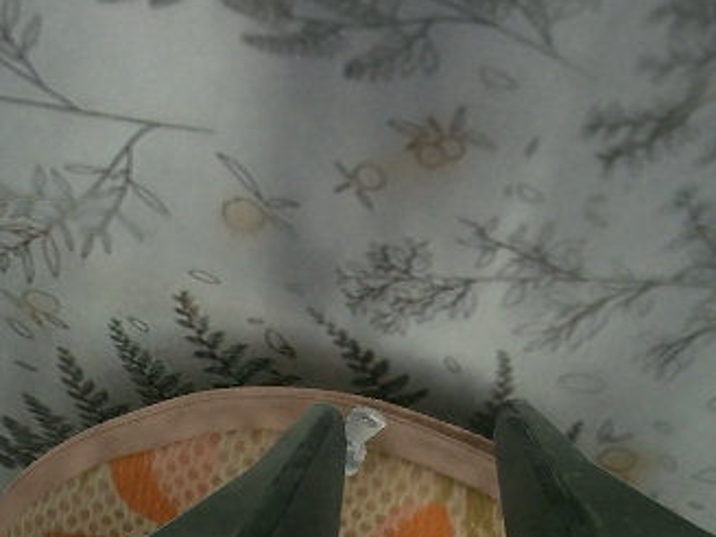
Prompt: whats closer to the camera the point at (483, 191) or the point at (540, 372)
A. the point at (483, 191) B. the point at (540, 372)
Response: A.

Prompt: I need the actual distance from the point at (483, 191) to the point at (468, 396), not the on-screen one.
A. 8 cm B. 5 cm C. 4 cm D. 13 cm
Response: B.

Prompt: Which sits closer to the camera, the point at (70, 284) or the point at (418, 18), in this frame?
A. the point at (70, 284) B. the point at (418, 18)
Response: B.

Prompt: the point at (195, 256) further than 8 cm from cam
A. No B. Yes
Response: B.

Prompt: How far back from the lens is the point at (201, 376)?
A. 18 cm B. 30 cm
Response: A.

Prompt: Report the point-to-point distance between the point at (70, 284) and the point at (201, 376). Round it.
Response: 4 cm.

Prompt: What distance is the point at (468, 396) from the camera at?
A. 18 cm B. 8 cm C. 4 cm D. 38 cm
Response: A.

